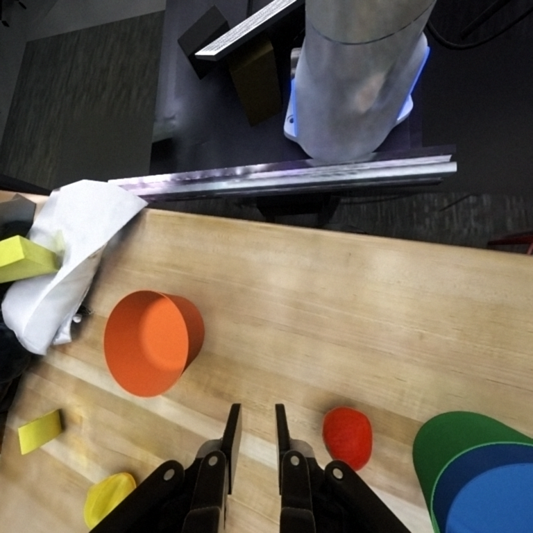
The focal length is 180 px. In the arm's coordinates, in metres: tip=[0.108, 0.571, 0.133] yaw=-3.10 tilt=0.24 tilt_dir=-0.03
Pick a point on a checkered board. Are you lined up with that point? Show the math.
Checkered board: pixel (266, 22)
Spot straight below the gripper: (278, 362)
Offset right in the picture: about -0.010 m
Offset up in the picture: about 0.437 m
Picture right, in the arm's axes = (cos(yaw), sin(yaw)) = (cos(-3.10), sin(-3.10)) = (-0.999, -0.042)
Picture up, in the arm's axes = (-sin(yaw), cos(yaw)) = (0.042, -0.999)
Move = offset right * picture right + offset up * picture up = -0.010 * (-0.999, -0.042) + 0.437 * (0.042, -0.999) = (0.028, -0.436) m
Goal = tip + move = (0.108, 0.571) + (0.028, -0.436) = (0.136, 0.135) m
Length of the move = sqrt(0.028^2 + (-0.436)^2) = 0.437 m
Lined up (within 0.02 m)? 0.437 >= 0.02, so no
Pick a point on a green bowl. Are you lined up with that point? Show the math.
Green bowl: pixel (431, 453)
Spot straight below the gripper: (278, 362)
Offset right in the picture: about 0.134 m
Offset up in the picture: about -0.047 m
Picture right, in the arm's axes = (cos(yaw), sin(yaw)) = (cos(-3.10), sin(-3.10)) = (-0.999, -0.042)
Picture up, in the arm's axes = (-sin(yaw), cos(yaw)) = (0.042, -0.999)
Move = offset right * picture right + offset up * picture up = 0.134 * (-0.999, -0.042) + (-0.047) * (0.042, -0.999) = (-0.136, 0.041) m
Goal = tip + move = (0.108, 0.571) + (-0.136, 0.041) = (-0.028, 0.612) m
Length of the move = sqrt((-0.136)^2 + 0.041^2) = 0.142 m
Lined up (within 0.02 m)? 0.142 >= 0.02, so no
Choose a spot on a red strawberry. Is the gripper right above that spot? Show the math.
Red strawberry: pixel (350, 433)
Spot straight below the gripper: (278, 362)
Offset right in the picture: about 0.070 m
Offset up in the picture: about -0.037 m
Picture right, in the arm's axes = (cos(yaw), sin(yaw)) = (cos(-3.10), sin(-3.10)) = (-0.999, -0.042)
Picture up, in the arm's axes = (-sin(yaw), cos(yaw)) = (0.042, -0.999)
Move = offset right * picture right + offset up * picture up = 0.070 * (-0.999, -0.042) + (-0.037) * (0.042, -0.999) = (-0.071, 0.034) m
Goal = tip + move = (0.108, 0.571) + (-0.071, 0.034) = (0.037, 0.605) m
Length of the move = sqrt((-0.071)^2 + 0.034^2) = 0.079 m
Lined up (within 0.02 m)? 0.079 >= 0.02, so no
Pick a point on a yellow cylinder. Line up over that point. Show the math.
Yellow cylinder: pixel (50, 423)
Spot straight below the gripper: (278, 362)
Offset right in the picture: about -0.348 m
Offset up in the picture: about -0.117 m
Picture right, in the arm's axes = (cos(yaw), sin(yaw)) = (cos(-3.10), sin(-3.10)) = (-0.999, -0.042)
Picture up, in the arm's axes = (-sin(yaw), cos(yaw)) = (0.042, -0.999)
Move = offset right * picture right + offset up * picture up = -0.348 * (-0.999, -0.042) + (-0.117) * (0.042, -0.999) = (0.343, 0.131) m
Goal = tip + move = (0.108, 0.571) + (0.343, 0.131) = (0.451, 0.702) m
Length of the move = sqrt(0.343^2 + 0.131^2) = 0.367 m
Lined up already (within 0.02 m)? 0.367 >= 0.02, so no
